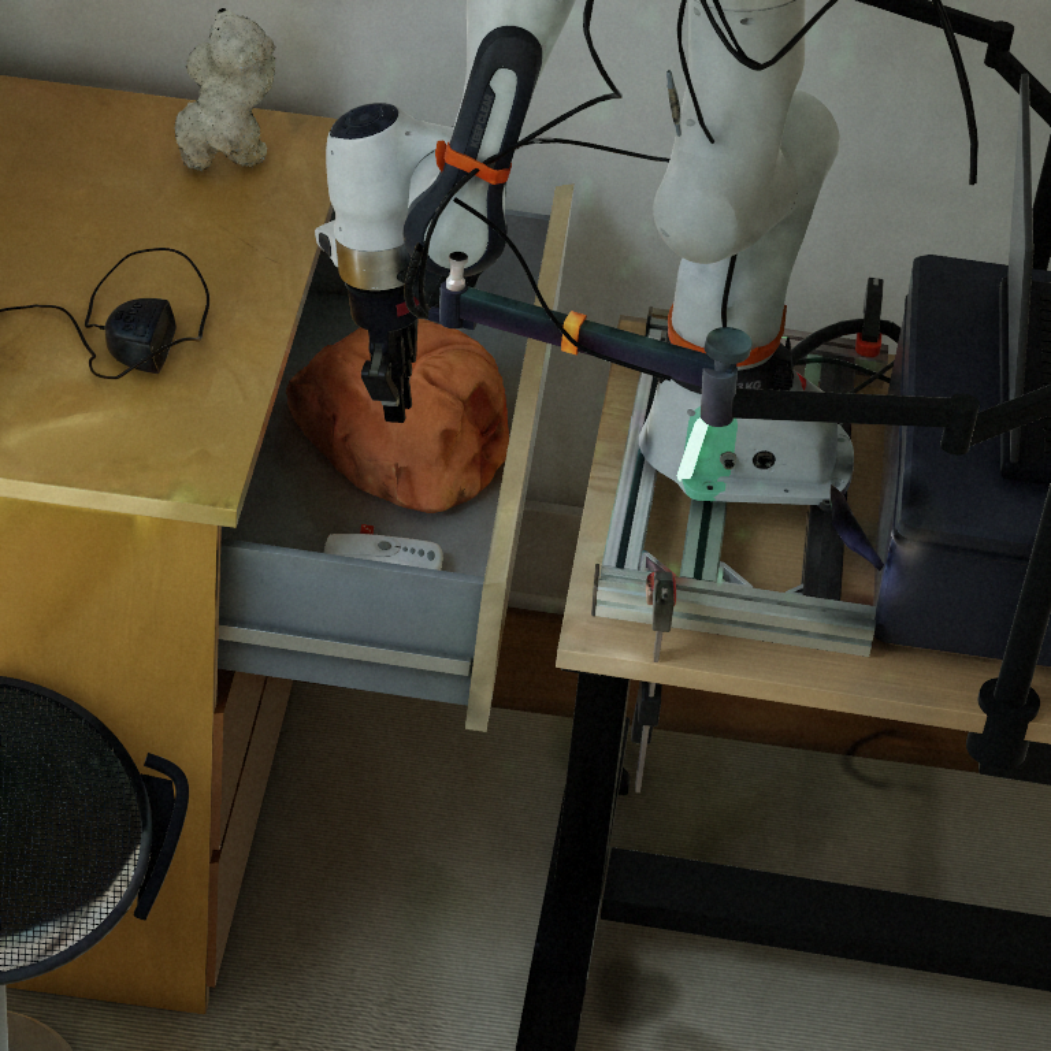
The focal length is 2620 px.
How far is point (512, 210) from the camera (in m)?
3.263
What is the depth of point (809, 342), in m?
2.916
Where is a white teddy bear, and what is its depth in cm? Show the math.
Position in the image: (245, 63)
Endpoints: (219, 151), (233, 12)
Size in the image = √((233 - 219)² + (151 - 12)²) = 140 px
Real size ≈ 16.2 cm
Depth = focal length · real size / size in the image = 2620 · 16.2 / 140 = 303.2 cm
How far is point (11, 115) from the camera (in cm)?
318.5
